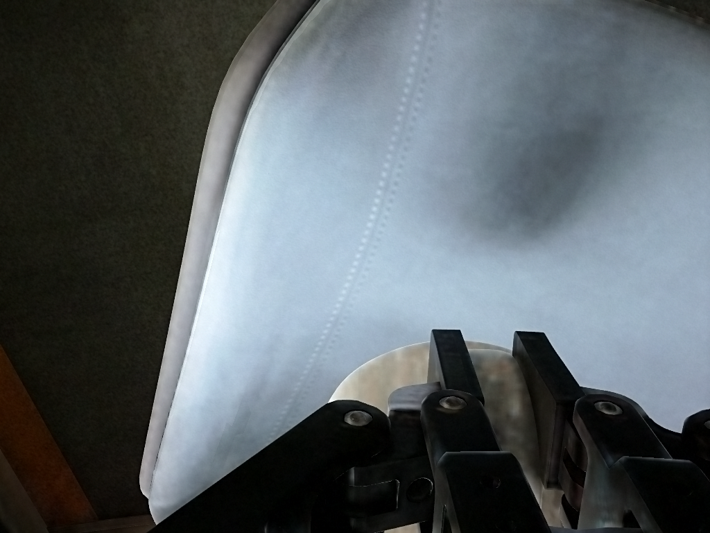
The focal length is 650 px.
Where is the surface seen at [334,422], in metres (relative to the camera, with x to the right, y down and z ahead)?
(-0.004, 0.028, 0.115)

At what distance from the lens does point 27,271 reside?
1.084 m

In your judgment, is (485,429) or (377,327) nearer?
(485,429)

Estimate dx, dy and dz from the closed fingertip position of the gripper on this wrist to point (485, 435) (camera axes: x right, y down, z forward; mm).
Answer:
(-11, 3, -57)

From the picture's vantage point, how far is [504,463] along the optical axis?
0.097 metres

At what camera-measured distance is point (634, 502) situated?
95mm

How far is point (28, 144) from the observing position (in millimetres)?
987

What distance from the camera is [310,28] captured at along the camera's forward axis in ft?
0.837

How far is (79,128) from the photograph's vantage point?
966mm

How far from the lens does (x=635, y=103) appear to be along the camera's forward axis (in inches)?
11.31

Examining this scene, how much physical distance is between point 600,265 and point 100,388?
3.459ft

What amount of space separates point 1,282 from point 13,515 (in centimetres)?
49.2

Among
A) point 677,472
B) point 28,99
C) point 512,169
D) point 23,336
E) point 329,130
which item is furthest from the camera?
point 23,336

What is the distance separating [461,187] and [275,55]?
104mm

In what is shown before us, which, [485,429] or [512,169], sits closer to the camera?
[485,429]

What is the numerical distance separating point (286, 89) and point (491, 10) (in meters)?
0.096

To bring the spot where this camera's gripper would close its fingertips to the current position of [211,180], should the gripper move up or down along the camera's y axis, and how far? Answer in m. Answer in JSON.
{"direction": "up", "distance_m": 0.063}

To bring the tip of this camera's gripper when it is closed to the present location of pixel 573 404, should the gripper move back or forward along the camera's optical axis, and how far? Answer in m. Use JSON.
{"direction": "back", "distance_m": 0.038}

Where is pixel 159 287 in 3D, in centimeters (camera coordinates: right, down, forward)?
(-32.3, 3.5, 106.6)

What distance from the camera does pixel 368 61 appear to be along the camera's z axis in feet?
0.878

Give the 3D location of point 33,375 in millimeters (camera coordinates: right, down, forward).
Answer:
(-584, 199, 1176)

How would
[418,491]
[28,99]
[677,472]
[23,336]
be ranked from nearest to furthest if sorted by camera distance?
[677,472], [418,491], [28,99], [23,336]

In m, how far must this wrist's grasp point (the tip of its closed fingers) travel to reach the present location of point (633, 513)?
0.075

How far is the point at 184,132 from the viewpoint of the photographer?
94.9 centimetres

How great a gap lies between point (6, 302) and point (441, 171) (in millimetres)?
1045

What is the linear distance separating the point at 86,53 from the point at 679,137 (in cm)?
85.4

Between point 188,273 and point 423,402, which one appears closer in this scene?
point 423,402
